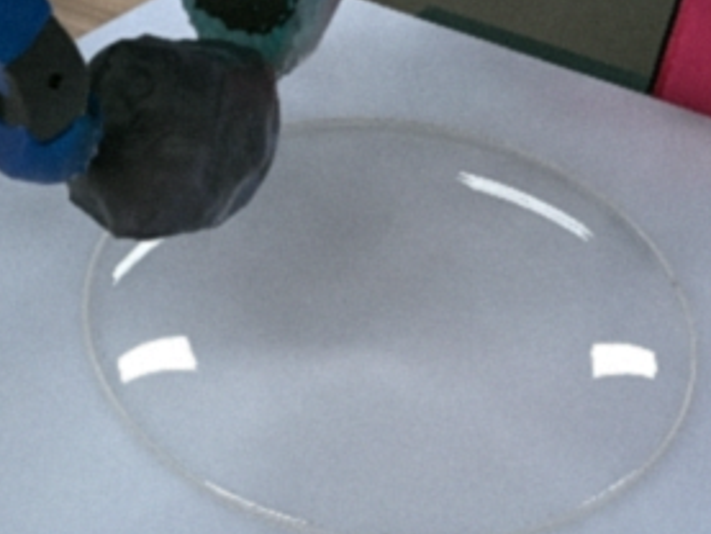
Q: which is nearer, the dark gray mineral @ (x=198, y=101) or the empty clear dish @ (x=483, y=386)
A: the dark gray mineral
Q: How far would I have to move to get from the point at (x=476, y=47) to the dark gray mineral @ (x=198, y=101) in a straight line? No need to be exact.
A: 12cm
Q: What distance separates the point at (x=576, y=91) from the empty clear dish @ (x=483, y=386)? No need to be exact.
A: 10cm
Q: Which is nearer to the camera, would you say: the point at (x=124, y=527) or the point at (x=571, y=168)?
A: the point at (x=124, y=527)
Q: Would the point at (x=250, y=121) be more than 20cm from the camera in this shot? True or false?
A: false
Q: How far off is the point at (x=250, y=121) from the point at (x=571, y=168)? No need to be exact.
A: 9cm
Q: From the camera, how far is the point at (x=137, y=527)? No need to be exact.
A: 12cm
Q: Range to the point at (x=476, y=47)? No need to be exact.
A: 22cm
